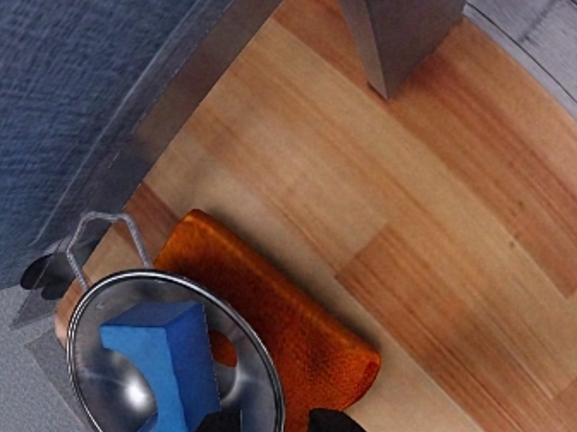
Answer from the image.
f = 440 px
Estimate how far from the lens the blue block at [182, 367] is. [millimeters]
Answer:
Approximately 145 mm.
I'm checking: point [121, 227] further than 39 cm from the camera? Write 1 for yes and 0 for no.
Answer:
0
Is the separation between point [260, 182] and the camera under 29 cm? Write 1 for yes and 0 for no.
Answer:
1
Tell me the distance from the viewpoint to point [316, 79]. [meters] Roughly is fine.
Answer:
Maybe 0.16 m.
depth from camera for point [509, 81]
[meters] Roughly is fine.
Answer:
I'd say 0.14 m.
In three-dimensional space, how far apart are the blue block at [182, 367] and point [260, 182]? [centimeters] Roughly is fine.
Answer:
Around 8 cm.
